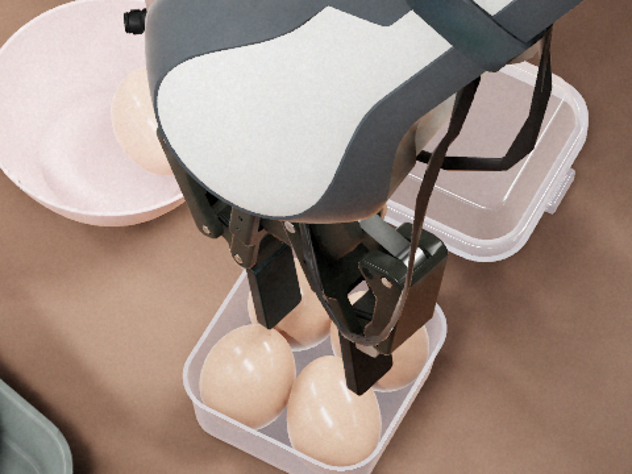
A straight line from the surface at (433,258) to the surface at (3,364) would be 0.9 ft long.
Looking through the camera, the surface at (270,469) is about 4.6 ft away.
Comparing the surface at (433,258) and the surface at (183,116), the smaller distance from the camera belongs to the surface at (183,116).
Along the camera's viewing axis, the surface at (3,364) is 4.7 ft out.
